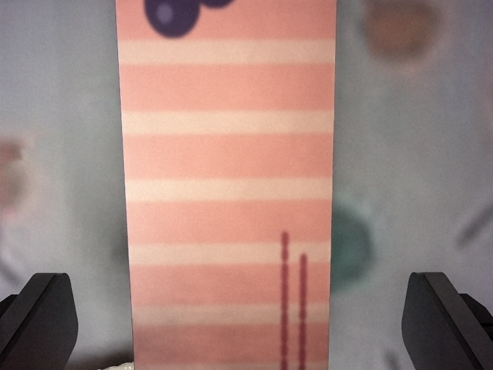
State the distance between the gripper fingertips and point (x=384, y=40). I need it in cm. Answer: The separation between the fingertips and point (x=384, y=40) measures 8.4 cm.
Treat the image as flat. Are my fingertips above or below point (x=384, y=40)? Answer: In the image, the fingertips are below point (x=384, y=40).
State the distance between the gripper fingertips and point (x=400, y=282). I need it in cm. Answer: The separation between the fingertips and point (x=400, y=282) measures 5.8 cm.
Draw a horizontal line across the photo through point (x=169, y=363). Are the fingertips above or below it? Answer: In the photo, the fingertips are above point (x=169, y=363).
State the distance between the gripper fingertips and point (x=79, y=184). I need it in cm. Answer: The separation between the fingertips and point (x=79, y=184) measures 6.0 cm.
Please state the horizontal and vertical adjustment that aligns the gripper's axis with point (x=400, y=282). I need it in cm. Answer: In the end effector's frame, pointing the fingers straight at point (x=400, y=282) calls for a shift of 5.2 cm right and 1.4 cm down.
